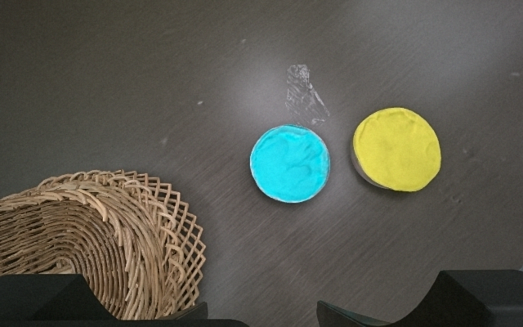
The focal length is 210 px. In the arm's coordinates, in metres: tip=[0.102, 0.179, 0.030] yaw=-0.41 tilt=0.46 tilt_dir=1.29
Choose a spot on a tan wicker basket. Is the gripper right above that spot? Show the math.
Tan wicker basket: pixel (104, 215)
Spot straight below the gripper: (267, 264)
Error right in the image ~ -0.132 m
Error up in the image ~ 0.059 m
Image right, in the arm's axes = (cos(yaw), sin(yaw)) = (cos(-0.41), sin(-0.41)) = (0.917, -0.399)
Image up, in the arm's axes = (-sin(yaw), cos(yaw)) = (0.399, 0.917)
Move = error right * image right + error up * image up = -0.132 * (0.917, -0.399) + 0.059 * (0.399, 0.917) = (-0.098, 0.107) m
New position = tip + move = (0.102, 0.179) + (-0.098, 0.107) = (0.004, 0.286) m
Length of the move = sqrt((-0.098)**2 + 0.107**2) = 0.145 m
Lined up (within 0.02 m)? 0.145 >= 0.02, so no
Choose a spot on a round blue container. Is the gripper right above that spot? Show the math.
Round blue container: pixel (288, 151)
Spot straight below the gripper: (267, 264)
Error right in the image ~ 0.026 m
Error up in the image ~ 0.124 m
Image right, in the arm's axes = (cos(yaw), sin(yaw)) = (cos(-0.41), sin(-0.41)) = (0.917, -0.399)
Image up, in the arm's axes = (-sin(yaw), cos(yaw)) = (0.399, 0.917)
Move = error right * image right + error up * image up = 0.026 * (0.917, -0.399) + 0.124 * (0.399, 0.917) = (0.073, 0.103) m
New position = tip + move = (0.102, 0.179) + (0.073, 0.103) = (0.175, 0.282) m
Length of the move = sqrt(0.073**2 + 0.103**2) = 0.126 m
Lined up (within 0.02 m)? 0.126 >= 0.02, so no
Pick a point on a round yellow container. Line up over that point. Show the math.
Round yellow container: pixel (386, 136)
Spot straight below the gripper: (267, 264)
Error right in the image ~ 0.134 m
Error up in the image ~ 0.138 m
Image right, in the arm's axes = (cos(yaw), sin(yaw)) = (cos(-0.41), sin(-0.41)) = (0.917, -0.399)
Image up, in the arm's axes = (-sin(yaw), cos(yaw)) = (0.399, 0.917)
Move = error right * image right + error up * image up = 0.134 * (0.917, -0.399) + 0.138 * (0.399, 0.917) = (0.178, 0.073) m
New position = tip + move = (0.102, 0.179) + (0.178, 0.073) = (0.280, 0.252) m
Length of the move = sqrt(0.178**2 + 0.073**2) = 0.192 m
Lined up to begin with (within 0.02 m)? 0.192 >= 0.02, so no
